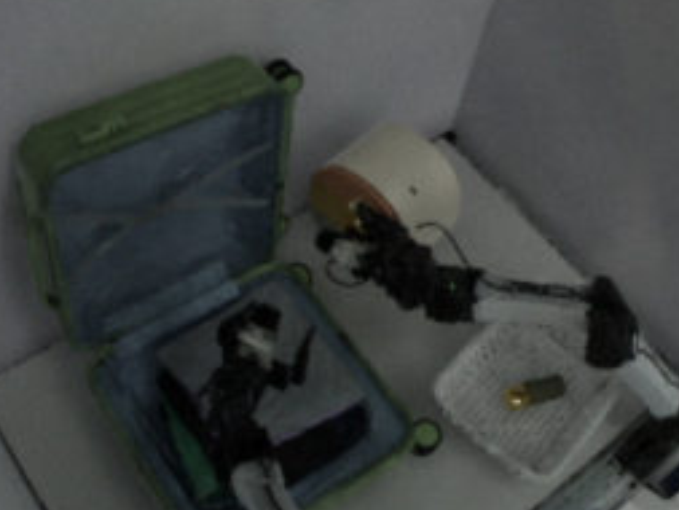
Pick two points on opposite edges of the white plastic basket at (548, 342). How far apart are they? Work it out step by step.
Physical size ≈ 26.6 cm
Opposite edges: (472, 341), (589, 437)
Size in the image = √((589 − 472)² + (437 − 341)²) = 151 px
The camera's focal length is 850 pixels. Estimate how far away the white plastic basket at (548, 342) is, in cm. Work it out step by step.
Depth = focal length × physical size / size in the image = 850 × 26.6 / 151 = 149.7 cm
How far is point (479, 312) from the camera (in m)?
1.291
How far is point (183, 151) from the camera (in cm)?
134.0
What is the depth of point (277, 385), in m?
1.208
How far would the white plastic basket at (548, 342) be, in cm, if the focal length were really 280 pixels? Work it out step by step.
Depth = focal length × physical size / size in the image = 280 × 26.6 / 151 = 49.3 cm
